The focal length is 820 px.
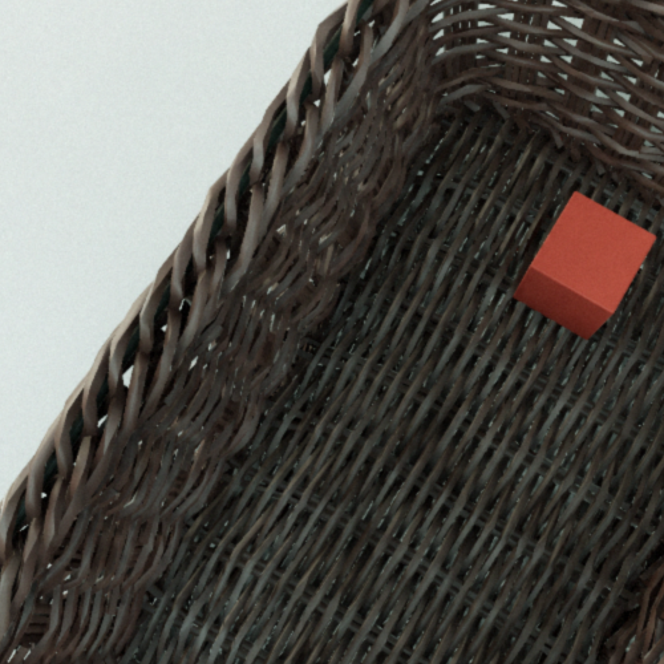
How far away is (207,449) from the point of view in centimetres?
25.5

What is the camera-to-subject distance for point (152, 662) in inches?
9.95

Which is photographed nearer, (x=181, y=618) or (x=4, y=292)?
(x=181, y=618)

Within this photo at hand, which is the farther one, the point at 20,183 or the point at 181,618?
the point at 20,183

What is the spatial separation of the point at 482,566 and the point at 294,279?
107 mm

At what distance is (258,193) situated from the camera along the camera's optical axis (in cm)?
22.4

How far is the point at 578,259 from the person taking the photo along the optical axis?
24.3 cm

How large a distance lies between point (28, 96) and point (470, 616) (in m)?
0.241

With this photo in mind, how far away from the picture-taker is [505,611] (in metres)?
0.248

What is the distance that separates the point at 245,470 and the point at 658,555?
138 millimetres

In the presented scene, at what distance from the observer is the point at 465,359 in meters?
0.266

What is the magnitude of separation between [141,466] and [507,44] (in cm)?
17.6

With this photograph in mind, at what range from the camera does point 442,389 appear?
0.268 metres

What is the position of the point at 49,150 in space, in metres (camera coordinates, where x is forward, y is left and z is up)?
(0.310, 0.101, 0.065)

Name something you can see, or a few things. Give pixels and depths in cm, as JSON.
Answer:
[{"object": "small red block", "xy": [592, 266], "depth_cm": 24.2}, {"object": "dark brown woven basket", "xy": [411, 117], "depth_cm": 27.9}]

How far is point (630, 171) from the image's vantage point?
0.931 ft

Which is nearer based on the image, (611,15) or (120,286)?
(611,15)

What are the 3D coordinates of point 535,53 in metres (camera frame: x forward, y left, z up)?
(0.272, -0.067, 0.091)
